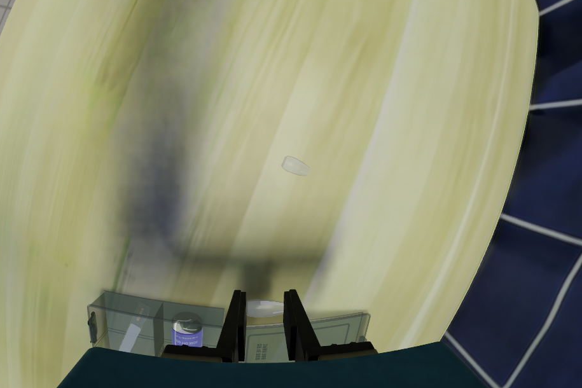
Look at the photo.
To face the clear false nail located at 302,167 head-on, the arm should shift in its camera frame up.
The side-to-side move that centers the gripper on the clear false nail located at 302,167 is 3.4 centimetres to the right.
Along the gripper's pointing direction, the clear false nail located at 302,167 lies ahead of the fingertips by 9.2 centimetres.
